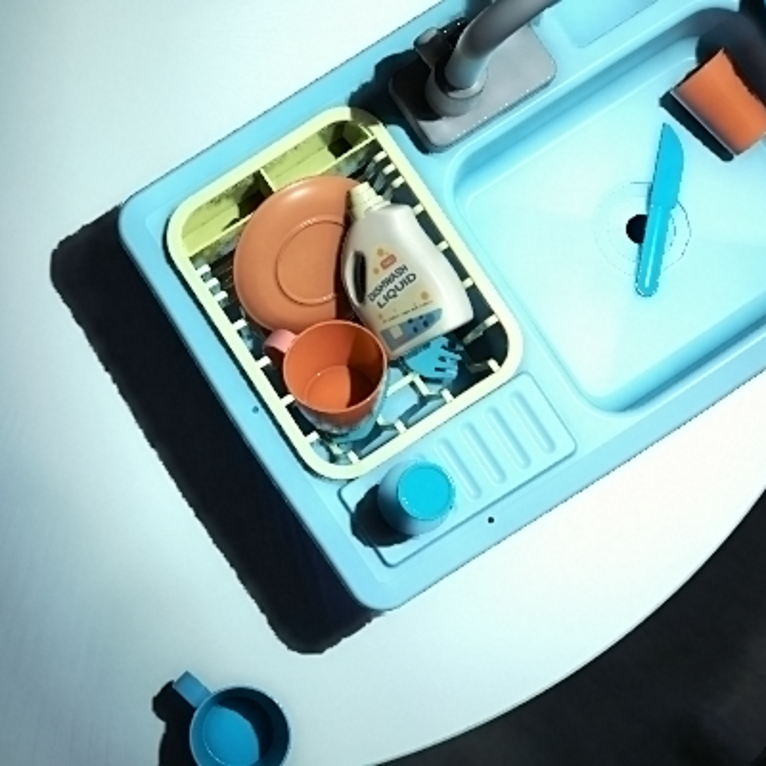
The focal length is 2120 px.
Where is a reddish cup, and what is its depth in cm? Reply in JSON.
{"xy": [713, 96], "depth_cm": 121.9}
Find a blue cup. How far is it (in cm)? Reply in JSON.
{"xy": [236, 722], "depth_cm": 124.3}
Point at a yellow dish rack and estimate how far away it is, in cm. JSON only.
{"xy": [330, 136], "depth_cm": 120.7}
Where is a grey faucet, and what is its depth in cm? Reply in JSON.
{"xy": [468, 77], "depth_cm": 110.2}
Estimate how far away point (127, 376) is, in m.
1.263
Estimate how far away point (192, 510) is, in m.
1.257
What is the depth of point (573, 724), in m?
2.307
